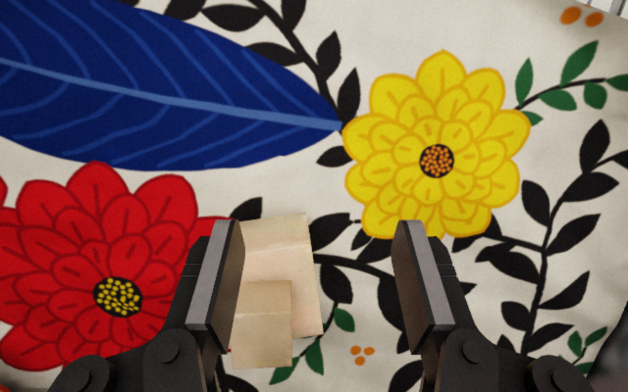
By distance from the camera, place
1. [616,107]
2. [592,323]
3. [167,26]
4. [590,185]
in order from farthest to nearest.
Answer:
[592,323] > [590,185] > [616,107] > [167,26]

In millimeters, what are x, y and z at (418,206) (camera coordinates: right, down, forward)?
(75, 7, 234)

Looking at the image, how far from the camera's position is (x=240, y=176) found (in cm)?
22.1

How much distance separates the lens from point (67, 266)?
0.750ft

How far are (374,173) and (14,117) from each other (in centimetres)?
23.3

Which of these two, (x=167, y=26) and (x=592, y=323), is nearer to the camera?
(x=167, y=26)

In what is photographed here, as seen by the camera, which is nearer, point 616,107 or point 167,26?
point 167,26

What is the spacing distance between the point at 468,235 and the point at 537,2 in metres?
0.158

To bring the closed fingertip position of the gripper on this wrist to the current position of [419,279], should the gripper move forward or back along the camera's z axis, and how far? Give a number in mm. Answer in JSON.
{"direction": "back", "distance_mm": 23}

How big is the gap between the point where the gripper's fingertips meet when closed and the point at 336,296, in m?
0.149

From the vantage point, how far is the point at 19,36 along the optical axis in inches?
7.57

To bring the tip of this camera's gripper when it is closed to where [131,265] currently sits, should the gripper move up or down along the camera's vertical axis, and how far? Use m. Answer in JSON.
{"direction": "down", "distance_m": 0.033}

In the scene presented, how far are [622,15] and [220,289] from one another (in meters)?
0.298

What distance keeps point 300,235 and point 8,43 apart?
0.678 feet

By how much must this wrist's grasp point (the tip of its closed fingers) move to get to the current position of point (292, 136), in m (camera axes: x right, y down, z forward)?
(-0.016, -0.056, 0.104)

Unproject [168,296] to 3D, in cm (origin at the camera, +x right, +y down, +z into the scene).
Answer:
(-10.5, 7.3, 23.5)

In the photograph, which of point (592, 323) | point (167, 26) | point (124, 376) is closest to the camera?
point (124, 376)

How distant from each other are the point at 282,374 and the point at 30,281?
19.6 cm

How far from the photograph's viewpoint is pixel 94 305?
237mm

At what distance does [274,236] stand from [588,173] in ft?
0.765

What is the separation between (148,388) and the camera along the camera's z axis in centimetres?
7.2

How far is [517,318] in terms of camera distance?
0.270 m

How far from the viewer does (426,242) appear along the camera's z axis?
10.1 cm

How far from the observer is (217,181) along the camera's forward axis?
0.221 m

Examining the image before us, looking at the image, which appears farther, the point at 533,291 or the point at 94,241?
the point at 533,291

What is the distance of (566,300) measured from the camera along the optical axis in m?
0.260

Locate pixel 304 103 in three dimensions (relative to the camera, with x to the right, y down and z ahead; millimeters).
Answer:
(-6, -61, 214)
